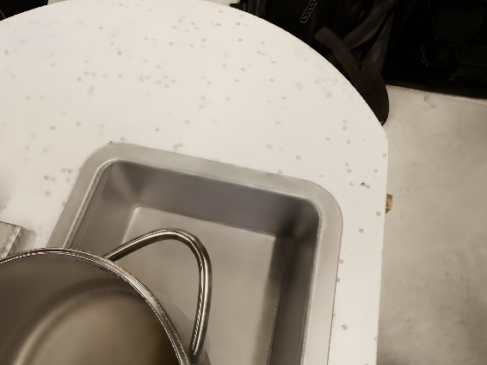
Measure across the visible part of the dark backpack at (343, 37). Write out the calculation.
Real size ≈ 17.3 cm
Opposite edges: (315, 34), (387, 42)
Size in the image = √((387 - 315)² + (42 - 34)²) = 72 px
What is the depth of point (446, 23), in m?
0.80
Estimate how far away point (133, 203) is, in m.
0.29
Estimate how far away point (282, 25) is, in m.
0.76
